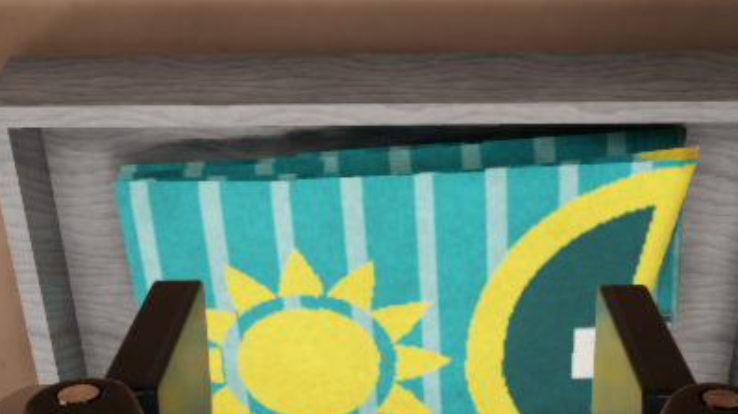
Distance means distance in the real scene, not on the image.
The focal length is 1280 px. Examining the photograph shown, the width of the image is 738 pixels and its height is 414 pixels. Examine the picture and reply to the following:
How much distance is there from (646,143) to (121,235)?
0.666 feet

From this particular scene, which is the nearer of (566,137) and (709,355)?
(566,137)

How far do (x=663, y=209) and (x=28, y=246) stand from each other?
0.228 m

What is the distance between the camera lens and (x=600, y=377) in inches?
6.95

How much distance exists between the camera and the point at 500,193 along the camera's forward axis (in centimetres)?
45.9

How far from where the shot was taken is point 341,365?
0.503 meters

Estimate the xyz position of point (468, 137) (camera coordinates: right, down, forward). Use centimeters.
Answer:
(3.7, -2.6, 47.2)

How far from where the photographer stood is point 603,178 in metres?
0.455

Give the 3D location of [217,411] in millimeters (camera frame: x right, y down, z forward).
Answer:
(-62, 83, 522)

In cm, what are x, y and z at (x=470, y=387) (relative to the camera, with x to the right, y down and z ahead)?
(4.1, 7.2, 50.7)

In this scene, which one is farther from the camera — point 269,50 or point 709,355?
point 709,355

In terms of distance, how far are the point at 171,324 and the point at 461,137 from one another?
31.8cm

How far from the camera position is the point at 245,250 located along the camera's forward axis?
47.8 cm

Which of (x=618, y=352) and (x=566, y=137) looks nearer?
(x=618, y=352)

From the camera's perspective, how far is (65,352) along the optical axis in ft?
1.651

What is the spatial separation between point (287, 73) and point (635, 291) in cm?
28.5

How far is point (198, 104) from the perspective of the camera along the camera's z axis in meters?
0.428

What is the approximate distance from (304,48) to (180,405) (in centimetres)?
31.1

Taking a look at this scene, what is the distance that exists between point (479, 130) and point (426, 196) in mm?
33

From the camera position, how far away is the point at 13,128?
441mm

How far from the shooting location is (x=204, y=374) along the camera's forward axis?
0.179 meters

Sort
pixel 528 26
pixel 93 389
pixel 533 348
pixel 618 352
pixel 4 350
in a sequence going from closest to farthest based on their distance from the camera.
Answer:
pixel 93 389, pixel 618 352, pixel 528 26, pixel 533 348, pixel 4 350

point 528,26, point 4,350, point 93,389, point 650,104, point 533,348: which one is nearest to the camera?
point 93,389
